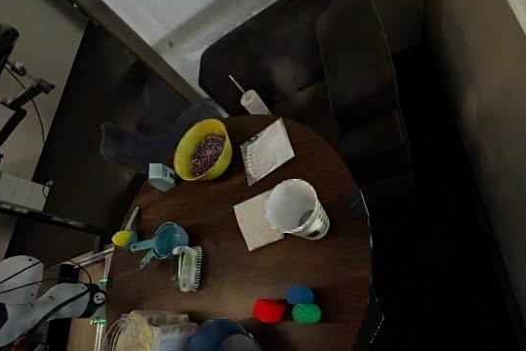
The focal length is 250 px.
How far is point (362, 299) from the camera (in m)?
0.415
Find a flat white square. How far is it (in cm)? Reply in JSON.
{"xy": [264, 147], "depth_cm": 62.5}
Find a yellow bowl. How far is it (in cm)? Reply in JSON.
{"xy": [223, 159], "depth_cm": 62.3}
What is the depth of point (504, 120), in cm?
78.9
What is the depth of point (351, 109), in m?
0.966
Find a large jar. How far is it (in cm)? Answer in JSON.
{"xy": [126, 340], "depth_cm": 49.0}
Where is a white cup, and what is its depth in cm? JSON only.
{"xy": [295, 197], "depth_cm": 46.1}
